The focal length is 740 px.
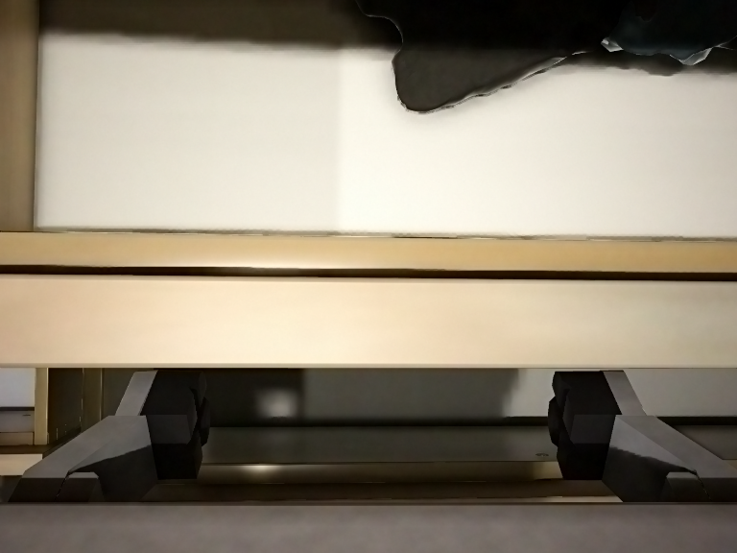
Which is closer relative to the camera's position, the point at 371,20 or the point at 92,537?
the point at 92,537

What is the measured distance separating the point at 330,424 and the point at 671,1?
384 millimetres

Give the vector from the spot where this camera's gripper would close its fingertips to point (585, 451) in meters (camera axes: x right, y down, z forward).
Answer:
(0.043, 0.010, -0.016)

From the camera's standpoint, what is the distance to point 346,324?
149 millimetres

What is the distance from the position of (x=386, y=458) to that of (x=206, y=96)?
9.42 inches

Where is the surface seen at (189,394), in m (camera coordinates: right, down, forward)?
(-0.037, 0.024, 0.155)

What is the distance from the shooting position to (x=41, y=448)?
64.7 cm

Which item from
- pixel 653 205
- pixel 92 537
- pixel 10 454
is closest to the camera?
pixel 92 537

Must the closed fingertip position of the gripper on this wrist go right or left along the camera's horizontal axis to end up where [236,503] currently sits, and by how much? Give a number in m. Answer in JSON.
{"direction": "left", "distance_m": 0.023}

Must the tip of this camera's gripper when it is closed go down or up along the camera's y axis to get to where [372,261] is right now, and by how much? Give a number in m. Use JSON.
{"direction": "up", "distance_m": 0.030}

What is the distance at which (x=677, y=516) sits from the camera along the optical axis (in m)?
0.115

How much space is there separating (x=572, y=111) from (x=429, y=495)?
0.214m

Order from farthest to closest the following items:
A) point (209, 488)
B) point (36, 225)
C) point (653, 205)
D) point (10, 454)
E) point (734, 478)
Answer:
point (10, 454)
point (209, 488)
point (653, 205)
point (36, 225)
point (734, 478)

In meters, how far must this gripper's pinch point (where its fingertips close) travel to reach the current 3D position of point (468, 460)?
0.292

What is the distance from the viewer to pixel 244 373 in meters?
0.567

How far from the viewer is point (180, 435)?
0.152 meters

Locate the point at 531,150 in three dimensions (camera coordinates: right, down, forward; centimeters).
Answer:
(7.3, -5.6, 33.3)

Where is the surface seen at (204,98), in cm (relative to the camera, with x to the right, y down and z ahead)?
(-7.1, -7.7, 32.2)

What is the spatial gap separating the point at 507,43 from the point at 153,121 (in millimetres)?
154

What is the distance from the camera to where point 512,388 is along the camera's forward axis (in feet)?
1.910

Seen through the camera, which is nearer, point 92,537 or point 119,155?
point 92,537

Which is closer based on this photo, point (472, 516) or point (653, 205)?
point (472, 516)

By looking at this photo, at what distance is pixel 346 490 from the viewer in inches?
16.43

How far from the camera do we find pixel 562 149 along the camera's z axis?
334mm

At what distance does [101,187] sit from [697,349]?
25.0cm

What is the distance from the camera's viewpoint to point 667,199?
0.337 metres

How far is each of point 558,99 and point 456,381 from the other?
0.293 m
